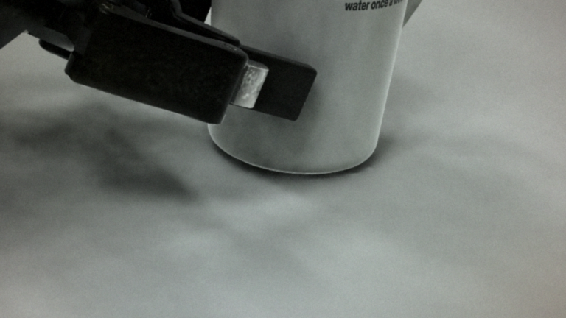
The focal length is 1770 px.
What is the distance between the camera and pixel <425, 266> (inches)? 24.9 in.
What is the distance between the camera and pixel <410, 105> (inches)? 30.9 in.
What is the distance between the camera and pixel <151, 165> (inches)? 27.2 in.
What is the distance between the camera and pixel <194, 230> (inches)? 25.2 in.
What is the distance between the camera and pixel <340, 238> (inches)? 25.5 in.
